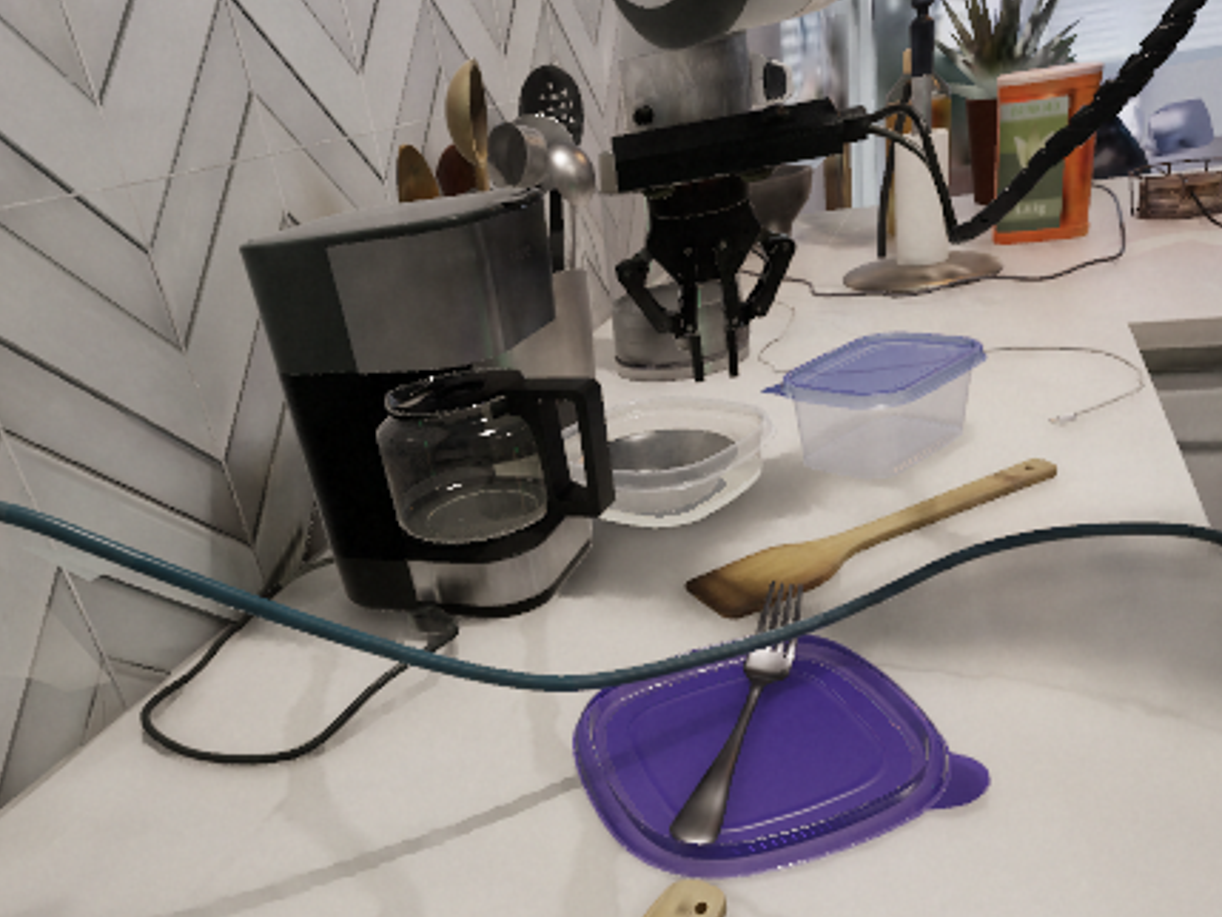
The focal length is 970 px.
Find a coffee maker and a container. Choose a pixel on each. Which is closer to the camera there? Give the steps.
Coffee maker: pixel (457, 271), depth: about 54.5 cm
Container: pixel (938, 414), depth: about 76.0 cm
Comparison: 54.5 < 76.0
Closer: coffee maker
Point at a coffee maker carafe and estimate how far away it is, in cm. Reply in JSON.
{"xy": [457, 445], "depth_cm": 61.2}
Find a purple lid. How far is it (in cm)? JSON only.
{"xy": [636, 750], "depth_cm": 50.0}
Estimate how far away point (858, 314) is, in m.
1.19
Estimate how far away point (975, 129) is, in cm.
164.3
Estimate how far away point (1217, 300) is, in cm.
101.7
